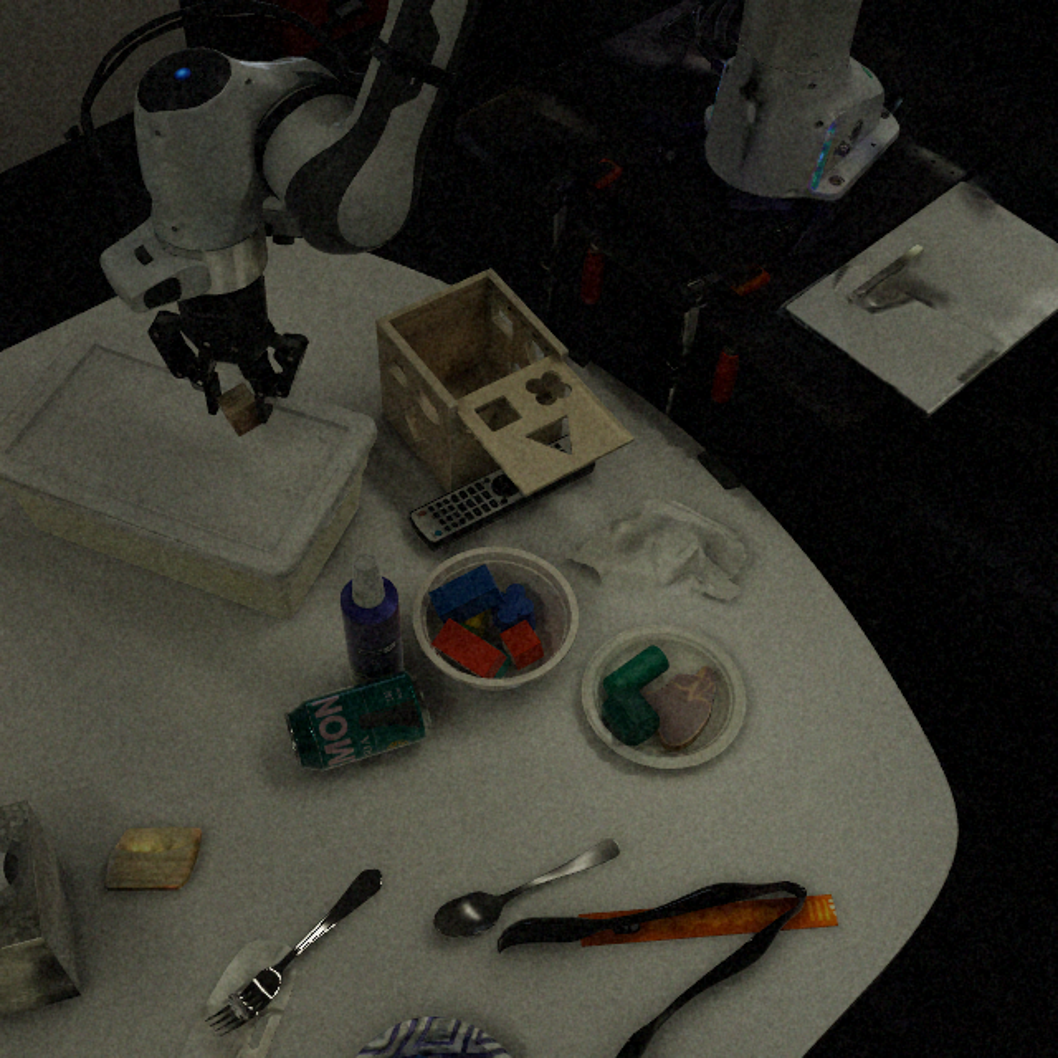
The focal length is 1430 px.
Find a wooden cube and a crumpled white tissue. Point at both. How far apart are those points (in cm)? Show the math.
Wooden cube: at (235, 399), depth ~ 130.4 cm
Crumpled white tissue: at (650, 552), depth ~ 142.3 cm
Gap across the image ~ 41.5 cm
Depth gap = 142.3 - 130.4 = 11.9 cm
Distance = sqrt(gap across the image**2 + depth gap**2) = sqrt(41.5**2 + 11.9**2) = 43.2 cm
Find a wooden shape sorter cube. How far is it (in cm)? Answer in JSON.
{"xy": [428, 381], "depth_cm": 138.1}
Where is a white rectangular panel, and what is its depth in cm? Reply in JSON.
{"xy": [911, 300], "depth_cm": 145.2}
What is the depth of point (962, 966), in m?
1.967
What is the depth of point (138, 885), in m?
1.211
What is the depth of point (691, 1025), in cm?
116.3
